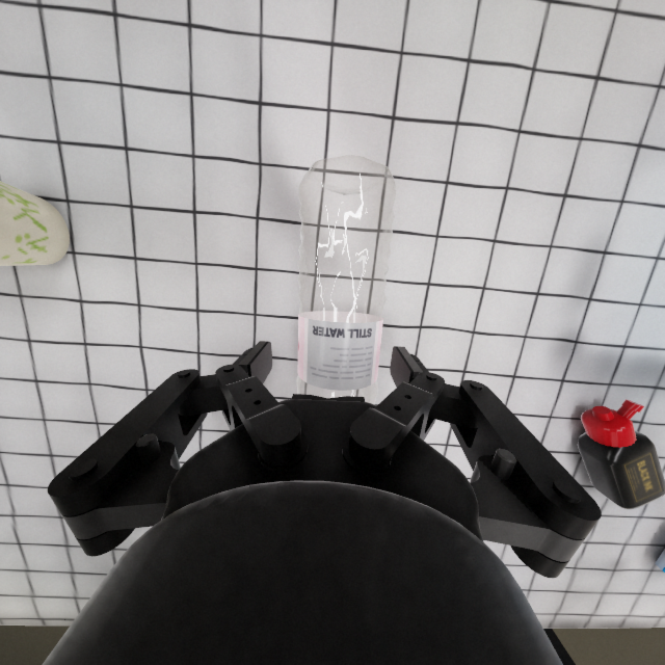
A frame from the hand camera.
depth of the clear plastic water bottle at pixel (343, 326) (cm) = 12
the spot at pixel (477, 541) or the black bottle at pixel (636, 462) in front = spot at pixel (477, 541)
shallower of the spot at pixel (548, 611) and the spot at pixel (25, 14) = spot at pixel (25, 14)
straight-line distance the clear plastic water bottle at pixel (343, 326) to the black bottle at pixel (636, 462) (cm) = 29
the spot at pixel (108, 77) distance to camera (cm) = 14
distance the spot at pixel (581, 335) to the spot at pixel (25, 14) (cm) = 47
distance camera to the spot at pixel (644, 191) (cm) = 17
